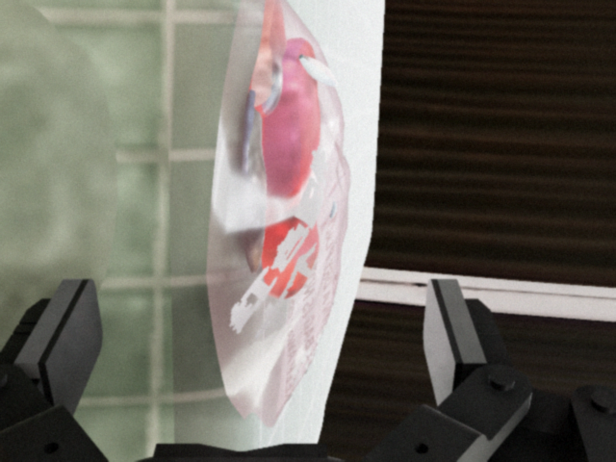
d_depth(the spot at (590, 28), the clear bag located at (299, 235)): 978 millimeters
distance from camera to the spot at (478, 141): 1201 millimeters
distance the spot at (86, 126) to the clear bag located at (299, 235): 67 millimeters
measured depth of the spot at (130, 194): 206 millimeters
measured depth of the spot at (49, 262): 205 millimeters
